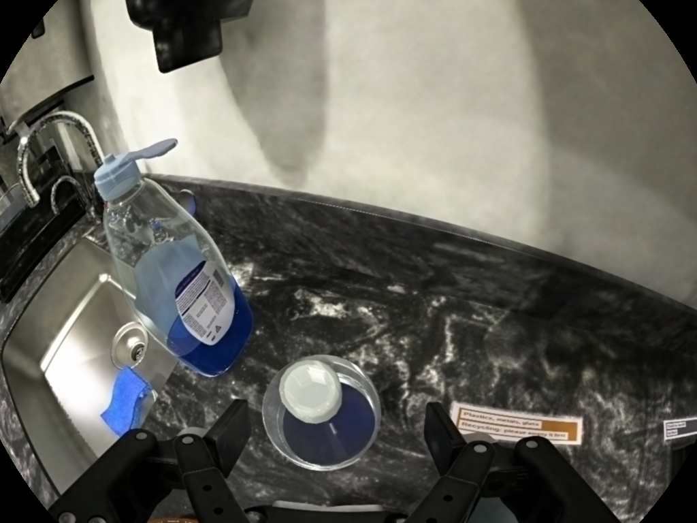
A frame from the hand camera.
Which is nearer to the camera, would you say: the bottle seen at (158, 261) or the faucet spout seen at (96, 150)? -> the bottle
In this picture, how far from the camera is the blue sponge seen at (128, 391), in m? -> roughly 0.288 m
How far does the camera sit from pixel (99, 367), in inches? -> roughly 14.6 in
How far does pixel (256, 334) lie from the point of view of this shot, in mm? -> roughly 296 mm
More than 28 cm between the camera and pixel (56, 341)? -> yes
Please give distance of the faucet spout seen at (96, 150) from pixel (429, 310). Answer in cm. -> roughly 55.6 cm
